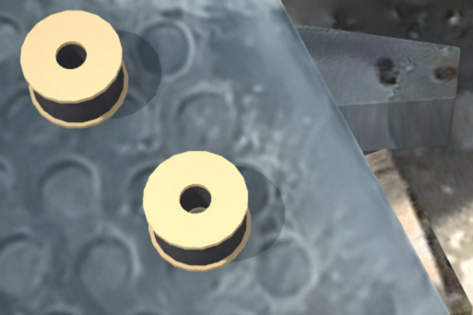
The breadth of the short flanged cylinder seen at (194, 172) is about 2.5 centimetres.
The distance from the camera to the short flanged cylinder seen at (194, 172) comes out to 50.4 centimetres.
